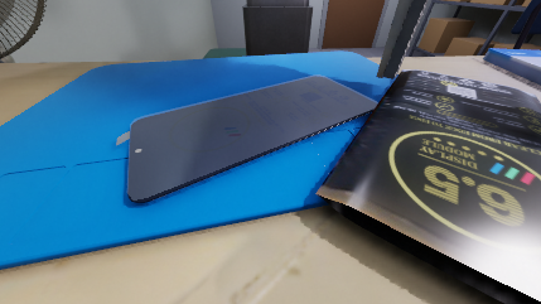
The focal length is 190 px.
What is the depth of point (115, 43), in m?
1.006
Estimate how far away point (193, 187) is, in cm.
8.1
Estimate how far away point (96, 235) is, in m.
0.066
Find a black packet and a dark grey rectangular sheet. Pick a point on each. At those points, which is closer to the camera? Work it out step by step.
Black packet: pixel (479, 218), depth ≈ 6.1 cm
Dark grey rectangular sheet: pixel (203, 140), depth ≈ 9.9 cm
Depths: 6.1 < 9.9
Answer: black packet
